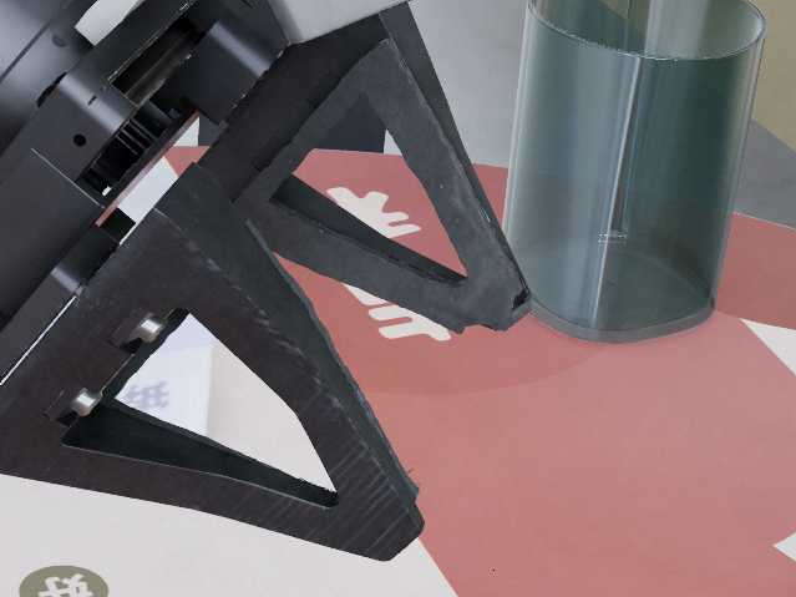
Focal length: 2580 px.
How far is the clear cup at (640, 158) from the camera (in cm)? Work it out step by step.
Physical size ≈ 6.6 cm
Opposite edges: (511, 135), (739, 177)
Size in the image = √((739 − 511)² + (177 − 135)²) = 232 px
Distance = focal length × physical size / size in the image = 2580 × 6.6 / 232 = 73.4 cm
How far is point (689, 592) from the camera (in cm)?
62.9
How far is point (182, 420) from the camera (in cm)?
65.9
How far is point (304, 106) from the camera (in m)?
0.55
